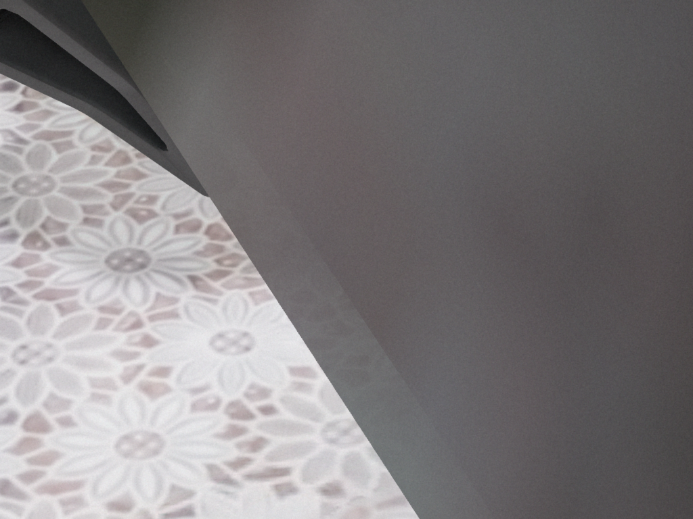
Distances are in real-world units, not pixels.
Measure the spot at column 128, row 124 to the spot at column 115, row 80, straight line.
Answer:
About 2.3 centimetres, straight-line.
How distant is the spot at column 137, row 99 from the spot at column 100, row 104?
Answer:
Approximately 2.1 centimetres.
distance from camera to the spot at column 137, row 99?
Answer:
53.7 centimetres, roughly.
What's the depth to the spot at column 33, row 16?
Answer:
I'd say 52.0 centimetres.
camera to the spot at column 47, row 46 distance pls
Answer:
56.0 centimetres or so.
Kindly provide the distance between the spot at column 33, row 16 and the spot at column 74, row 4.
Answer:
Around 0.8 centimetres.
